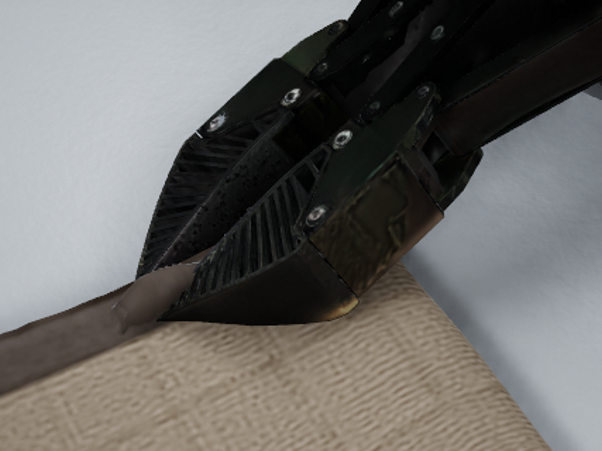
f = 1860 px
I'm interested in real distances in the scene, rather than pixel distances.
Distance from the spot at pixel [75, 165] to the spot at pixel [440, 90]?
12.4 centimetres

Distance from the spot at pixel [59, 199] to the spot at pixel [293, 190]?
8.6 centimetres

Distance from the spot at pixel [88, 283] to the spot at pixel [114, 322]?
3.6 centimetres

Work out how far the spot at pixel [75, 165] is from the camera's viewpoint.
54.8 centimetres

